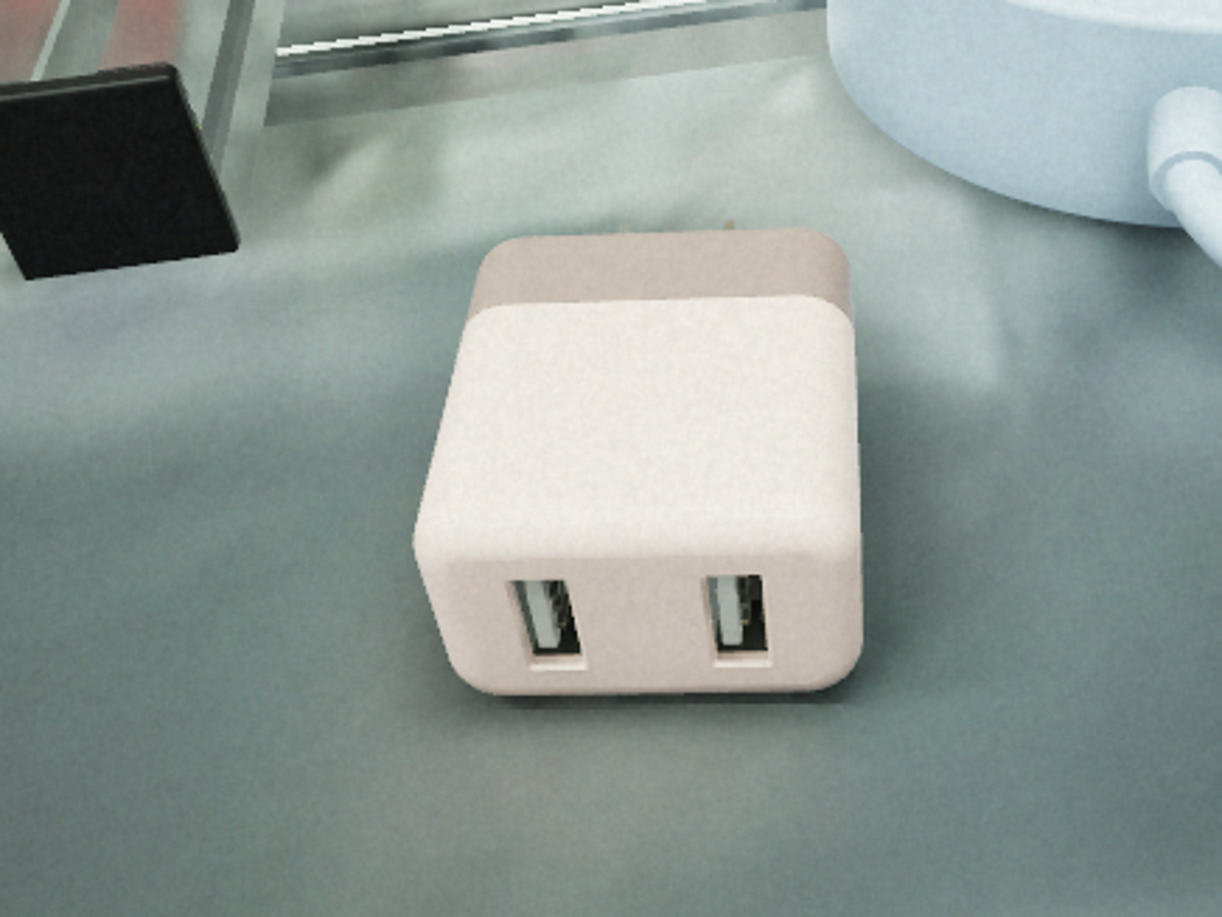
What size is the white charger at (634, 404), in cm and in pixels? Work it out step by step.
True span ≈ 5.1 cm
Edges: (631, 224), (641, 692)
Apparent span = √((641 − 631)² + (692 − 224)²) = 468 px
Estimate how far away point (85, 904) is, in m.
0.141
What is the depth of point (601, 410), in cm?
14.4
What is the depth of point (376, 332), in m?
0.197
